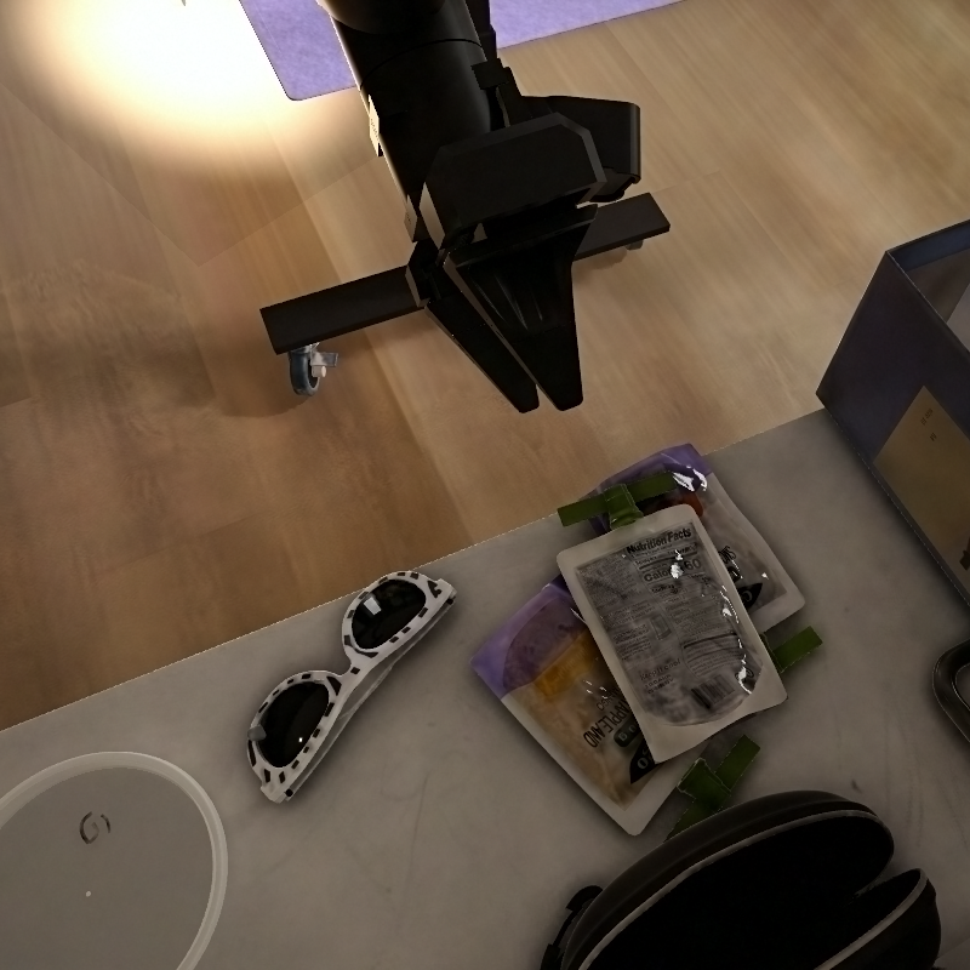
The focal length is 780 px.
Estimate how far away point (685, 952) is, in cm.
34.0
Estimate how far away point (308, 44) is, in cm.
145.6
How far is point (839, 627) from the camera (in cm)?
41.9
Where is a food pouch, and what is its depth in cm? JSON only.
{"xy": [657, 564], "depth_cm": 38.7}
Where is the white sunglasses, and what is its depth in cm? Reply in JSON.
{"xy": [376, 644], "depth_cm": 37.0}
